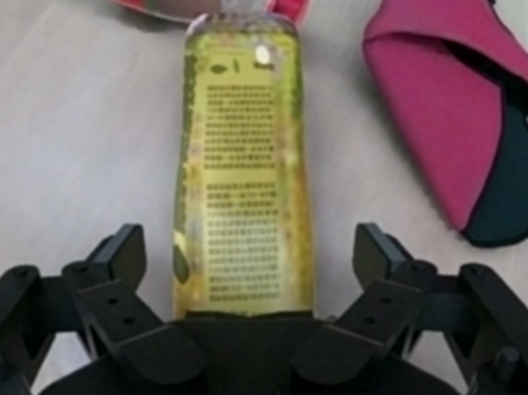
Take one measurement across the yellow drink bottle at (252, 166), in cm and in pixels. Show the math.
Actual span ≈ 5.2 cm
Endpoints: (179, 166), (305, 166)
Span in pixels = 305 − 179 = 126 px
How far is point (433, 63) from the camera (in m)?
0.201
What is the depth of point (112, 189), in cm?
20.5
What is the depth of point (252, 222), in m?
0.142
